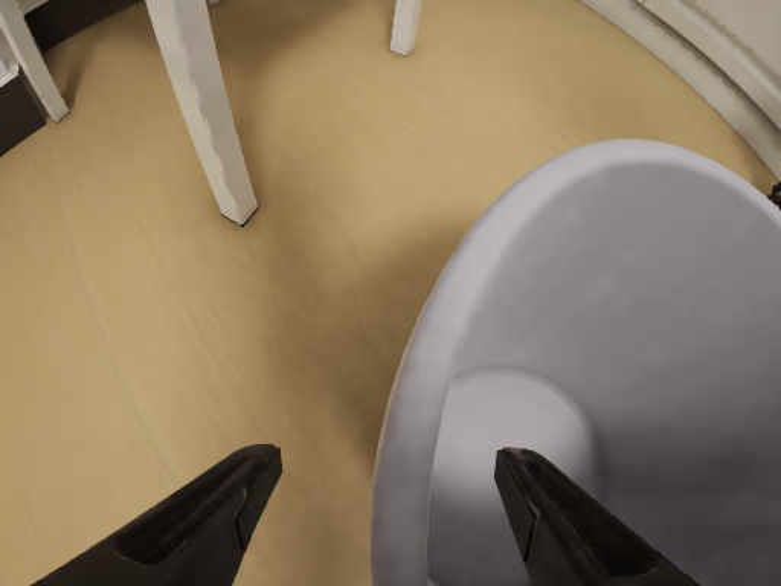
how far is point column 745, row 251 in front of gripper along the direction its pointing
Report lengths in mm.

about 49 mm

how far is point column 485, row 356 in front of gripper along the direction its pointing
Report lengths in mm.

about 184 mm

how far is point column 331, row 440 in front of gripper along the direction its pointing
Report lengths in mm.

about 183 mm

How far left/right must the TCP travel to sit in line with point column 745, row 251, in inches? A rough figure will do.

right: 6 in

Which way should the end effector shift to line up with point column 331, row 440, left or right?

left

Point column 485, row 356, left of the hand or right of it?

right

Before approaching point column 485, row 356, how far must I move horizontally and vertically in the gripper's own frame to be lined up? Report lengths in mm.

right: 64 mm and down: 19 mm

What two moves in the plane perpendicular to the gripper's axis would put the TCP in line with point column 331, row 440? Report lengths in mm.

left: 47 mm and down: 84 mm

